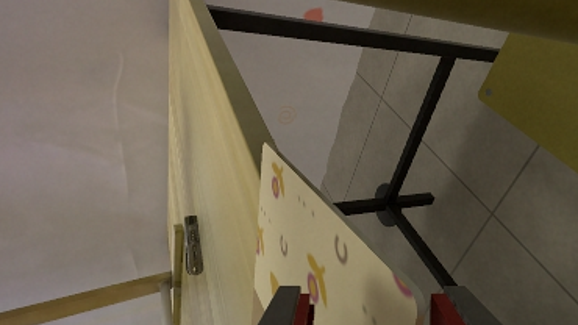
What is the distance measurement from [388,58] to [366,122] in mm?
270

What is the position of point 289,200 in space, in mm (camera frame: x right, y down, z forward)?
(2, 12, 122)

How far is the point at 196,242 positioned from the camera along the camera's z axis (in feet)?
1.169

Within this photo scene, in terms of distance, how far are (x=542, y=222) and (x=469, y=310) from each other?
0.880 meters

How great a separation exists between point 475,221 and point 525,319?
0.831 feet

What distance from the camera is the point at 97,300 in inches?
21.42

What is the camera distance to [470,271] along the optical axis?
954mm

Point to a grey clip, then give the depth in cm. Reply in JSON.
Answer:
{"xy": [192, 227], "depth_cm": 35.9}

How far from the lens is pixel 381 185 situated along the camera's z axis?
132.5cm

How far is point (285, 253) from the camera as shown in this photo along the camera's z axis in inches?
5.08

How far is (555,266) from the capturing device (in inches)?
28.70

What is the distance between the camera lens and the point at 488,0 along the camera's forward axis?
0.087 m

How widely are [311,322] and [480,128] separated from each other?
3.210 ft

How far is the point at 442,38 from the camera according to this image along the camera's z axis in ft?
3.310

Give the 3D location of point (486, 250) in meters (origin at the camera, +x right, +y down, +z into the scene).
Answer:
(0.524, 0.231, 0.901)
